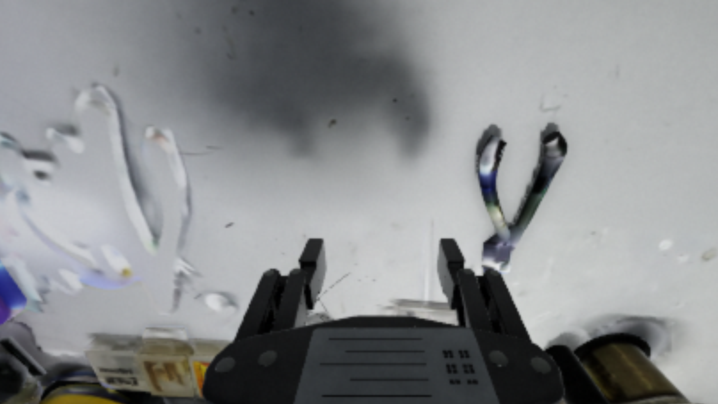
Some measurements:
Give me the depth of the surface at (143,397). Answer in a sentence. The surface at (143,397) lies at roughly 283 millimeters from the camera.
Could you estimate how far the small dark pliers at (551,159) is from the camera? Answer in a sentence. The camera sees the small dark pliers at (551,159) at a depth of 170 millimeters.
Depth comparison between the surface at (363,351) and the large flanged spool at (644,399): which is farther? Answer in a sentence. Seen from the camera, of the surface at (363,351) and the large flanged spool at (644,399) the further one is the large flanged spool at (644,399).
Depth reading at the surface at (228,358)? Answer in a sentence. The picture puts the surface at (228,358) at a depth of 73 millimeters.
